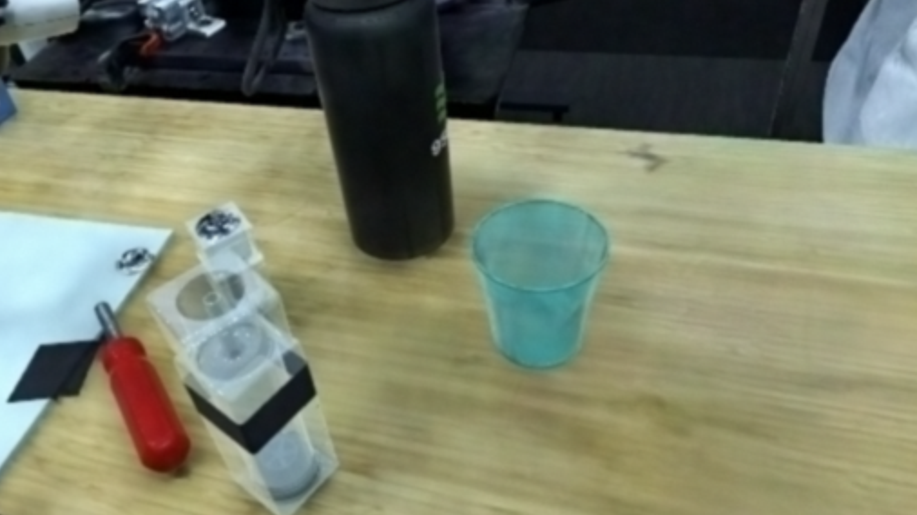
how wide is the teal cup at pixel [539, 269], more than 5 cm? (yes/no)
yes
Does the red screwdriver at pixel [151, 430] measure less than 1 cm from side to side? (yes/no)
no
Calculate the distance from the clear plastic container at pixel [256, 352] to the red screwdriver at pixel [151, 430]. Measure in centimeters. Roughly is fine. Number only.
14
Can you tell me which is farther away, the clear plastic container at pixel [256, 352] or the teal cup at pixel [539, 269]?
teal cup
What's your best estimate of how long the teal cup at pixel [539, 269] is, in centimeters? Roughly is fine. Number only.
10
